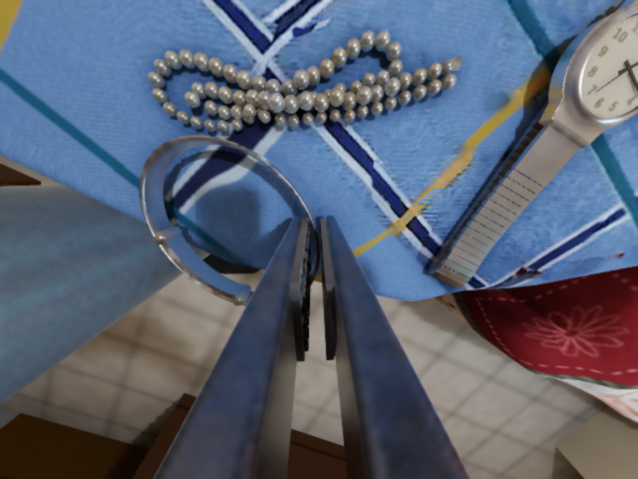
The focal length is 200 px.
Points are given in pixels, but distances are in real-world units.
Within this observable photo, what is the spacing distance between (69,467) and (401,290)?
181.6cm

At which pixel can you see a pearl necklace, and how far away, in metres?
(265,93), 0.074 metres

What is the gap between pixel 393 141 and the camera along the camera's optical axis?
0.296 ft

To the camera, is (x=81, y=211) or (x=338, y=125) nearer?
(x=338, y=125)

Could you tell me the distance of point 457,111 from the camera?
0.087 m

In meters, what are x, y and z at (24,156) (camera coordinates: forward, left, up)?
(0.090, 0.136, 0.038)

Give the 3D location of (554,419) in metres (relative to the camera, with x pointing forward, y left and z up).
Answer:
(1.053, -1.264, -0.965)

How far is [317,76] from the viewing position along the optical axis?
78mm

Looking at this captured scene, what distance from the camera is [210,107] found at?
0.080 m

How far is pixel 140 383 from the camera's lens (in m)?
0.945

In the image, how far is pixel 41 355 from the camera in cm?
15.5

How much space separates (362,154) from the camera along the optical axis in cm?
9.2

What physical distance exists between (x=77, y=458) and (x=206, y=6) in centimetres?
185.5

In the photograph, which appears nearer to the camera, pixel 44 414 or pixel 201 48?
pixel 201 48

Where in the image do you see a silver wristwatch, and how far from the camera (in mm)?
[582,72], 71 mm

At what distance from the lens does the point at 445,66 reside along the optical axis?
7.6cm

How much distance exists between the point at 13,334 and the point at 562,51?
347mm

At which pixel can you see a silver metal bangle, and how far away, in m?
(171, 238), 0.084 m

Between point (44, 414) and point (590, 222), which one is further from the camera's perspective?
point (44, 414)

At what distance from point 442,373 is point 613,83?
1221mm
